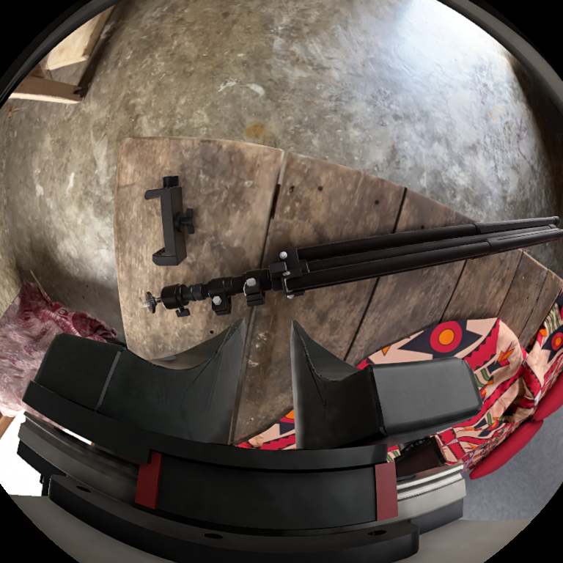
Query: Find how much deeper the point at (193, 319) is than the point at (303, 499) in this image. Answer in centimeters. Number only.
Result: 28.6
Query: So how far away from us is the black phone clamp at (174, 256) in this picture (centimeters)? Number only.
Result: 23.5
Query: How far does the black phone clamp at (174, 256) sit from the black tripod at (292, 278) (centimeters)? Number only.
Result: 12.6
